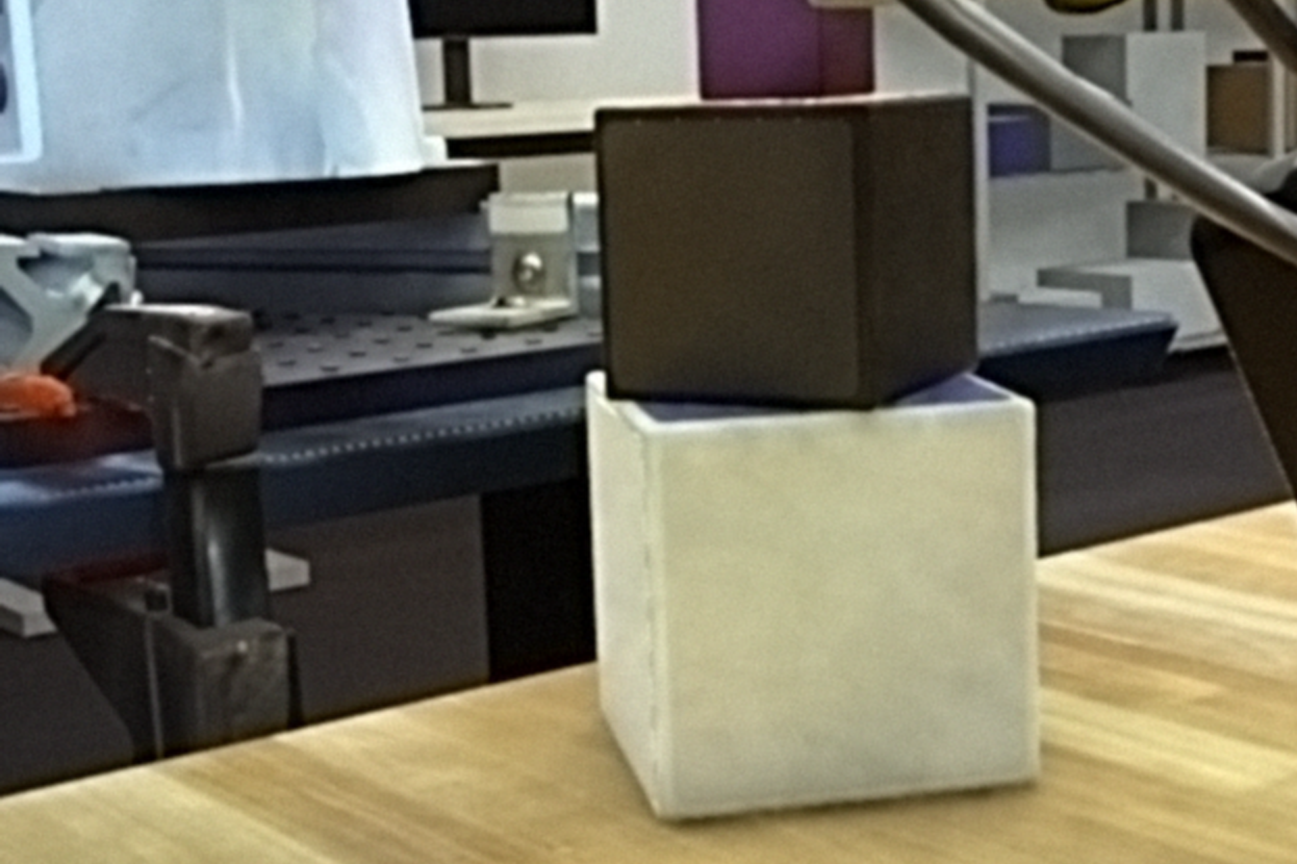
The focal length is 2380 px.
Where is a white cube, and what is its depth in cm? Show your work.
Position in the image: (756, 613)
Opposite edges: (810, 410), (817, 805)
Size in pixels = sqrt((817 - 810)^2 + (805 - 410)^2) = 395 px
Actual size: about 7.1 cm
Depth = focal length * actual size / size in pixels = 2380 * 7.1 / 395 = 42.8 cm
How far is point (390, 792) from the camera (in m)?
0.442
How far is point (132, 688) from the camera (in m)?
0.622
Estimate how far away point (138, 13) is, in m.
0.757
